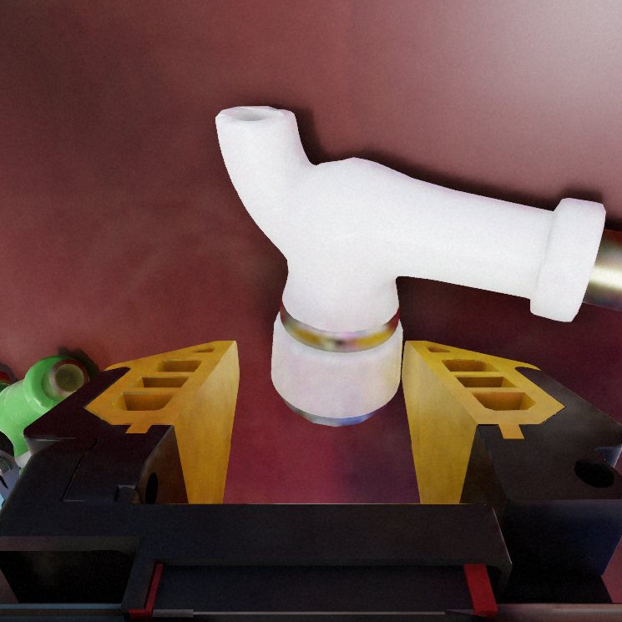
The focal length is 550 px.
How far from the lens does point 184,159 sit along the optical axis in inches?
7.07

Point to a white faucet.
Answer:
[356, 260]

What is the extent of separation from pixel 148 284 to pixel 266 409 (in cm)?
7.1

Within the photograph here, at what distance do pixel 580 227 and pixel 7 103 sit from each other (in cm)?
20.1

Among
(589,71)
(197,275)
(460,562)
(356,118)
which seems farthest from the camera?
(197,275)

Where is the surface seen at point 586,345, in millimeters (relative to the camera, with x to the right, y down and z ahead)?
(74, 9, 148)

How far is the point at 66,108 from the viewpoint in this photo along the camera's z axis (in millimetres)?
192

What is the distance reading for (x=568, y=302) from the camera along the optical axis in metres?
0.115

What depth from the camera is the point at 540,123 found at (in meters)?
0.124

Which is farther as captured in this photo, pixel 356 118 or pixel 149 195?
pixel 149 195

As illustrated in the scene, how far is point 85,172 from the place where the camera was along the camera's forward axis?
0.675 ft

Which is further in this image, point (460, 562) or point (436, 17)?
point (436, 17)

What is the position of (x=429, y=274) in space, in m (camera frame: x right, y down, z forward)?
(0.028, -0.009, 0.130)

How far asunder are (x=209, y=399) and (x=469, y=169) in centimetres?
8.5

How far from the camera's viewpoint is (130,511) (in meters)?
0.075

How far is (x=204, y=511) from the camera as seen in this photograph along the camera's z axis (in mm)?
75

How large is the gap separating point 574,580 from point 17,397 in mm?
277

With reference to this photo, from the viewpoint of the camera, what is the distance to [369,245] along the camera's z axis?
0.422 feet
